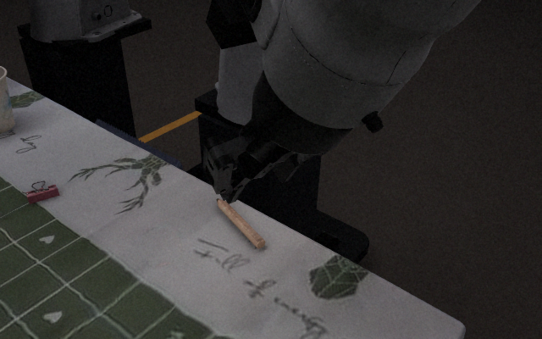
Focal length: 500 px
The spot at (x=272, y=161) sits 377mm from the camera.
The extra depth of the spot at (x=292, y=166) over the spot at (x=315, y=43) is 193mm.
The 3D distance between the pink binder clip @ (x=47, y=195) and the spot at (x=73, y=224) comes to 59mm.
